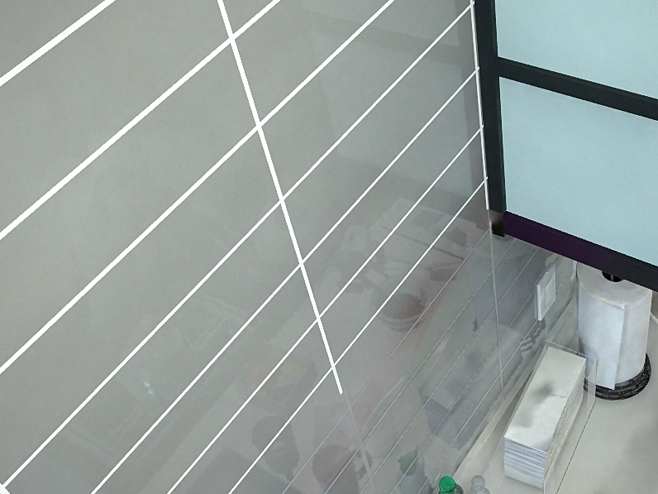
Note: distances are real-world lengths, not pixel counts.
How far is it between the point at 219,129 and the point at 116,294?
18.4cm

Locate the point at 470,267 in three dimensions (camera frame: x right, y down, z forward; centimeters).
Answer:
(23.2, 3.4, 145.1)

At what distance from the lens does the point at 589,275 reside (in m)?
1.73

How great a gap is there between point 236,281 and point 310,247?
0.415ft

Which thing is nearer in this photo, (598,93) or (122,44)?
(122,44)

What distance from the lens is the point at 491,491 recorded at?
5.908 feet

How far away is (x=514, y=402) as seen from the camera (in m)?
1.83

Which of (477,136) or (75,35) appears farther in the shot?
(477,136)

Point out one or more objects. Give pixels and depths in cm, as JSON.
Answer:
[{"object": "napkin holder", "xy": [503, 478], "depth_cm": 169.8}]

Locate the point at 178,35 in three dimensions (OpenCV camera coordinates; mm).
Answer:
(-129, -182, 770)

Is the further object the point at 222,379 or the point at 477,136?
the point at 477,136

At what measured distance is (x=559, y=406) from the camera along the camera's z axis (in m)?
1.72

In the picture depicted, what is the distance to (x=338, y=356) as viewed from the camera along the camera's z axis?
3.905ft

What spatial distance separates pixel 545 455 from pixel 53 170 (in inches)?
48.93

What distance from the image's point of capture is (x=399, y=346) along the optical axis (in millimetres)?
1334

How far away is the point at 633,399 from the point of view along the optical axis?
1.89 metres

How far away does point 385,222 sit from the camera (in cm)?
117.1

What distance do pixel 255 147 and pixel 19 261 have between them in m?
0.28
